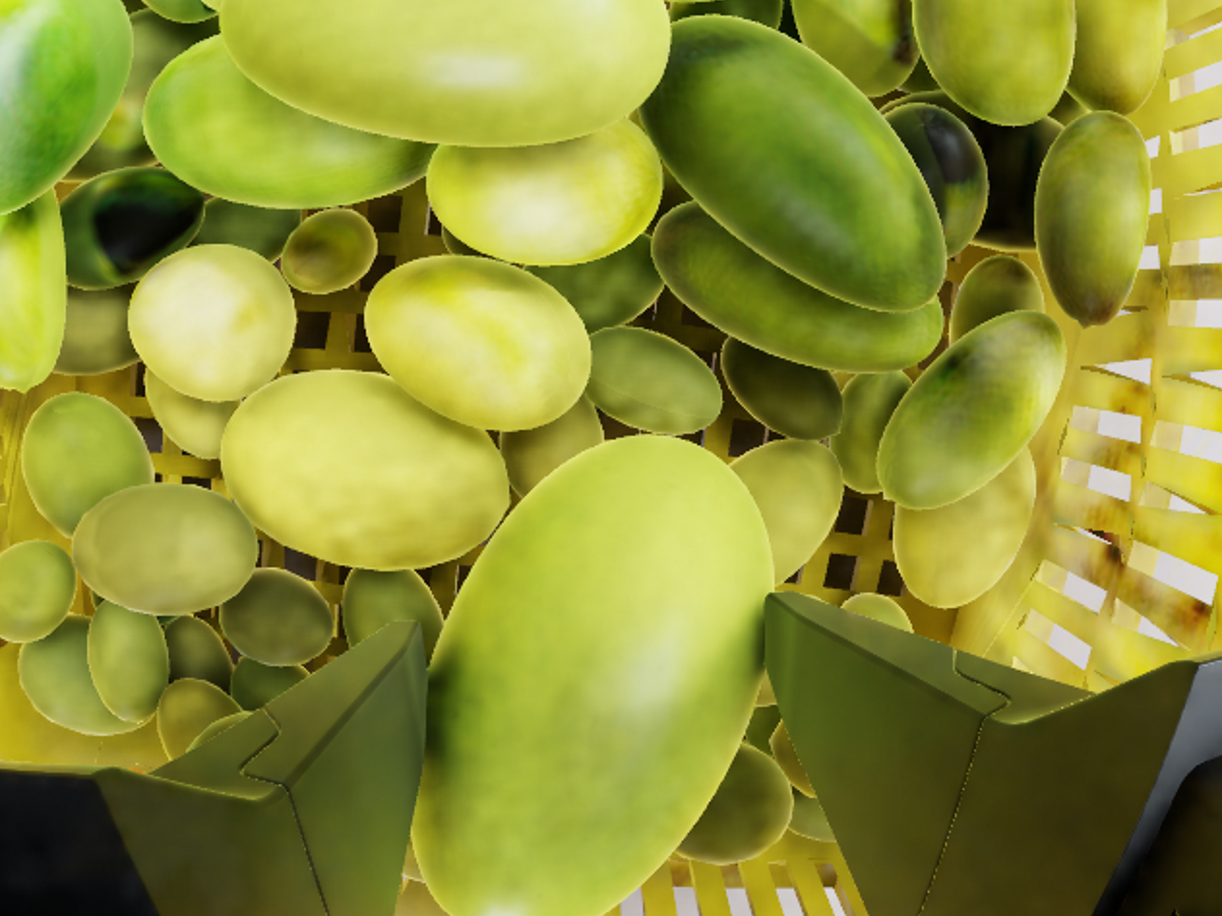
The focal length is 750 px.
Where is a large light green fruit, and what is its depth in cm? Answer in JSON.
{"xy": [570, 736], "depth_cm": 9.1}
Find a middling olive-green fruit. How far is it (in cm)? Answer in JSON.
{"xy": [155, 558], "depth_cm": 17.6}
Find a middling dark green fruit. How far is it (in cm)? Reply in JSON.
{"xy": [812, 150], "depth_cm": 10.9}
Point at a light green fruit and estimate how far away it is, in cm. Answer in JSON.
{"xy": [504, 24], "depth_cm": 8.6}
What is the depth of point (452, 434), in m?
0.182
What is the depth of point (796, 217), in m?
0.118
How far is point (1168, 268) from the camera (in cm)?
12.5
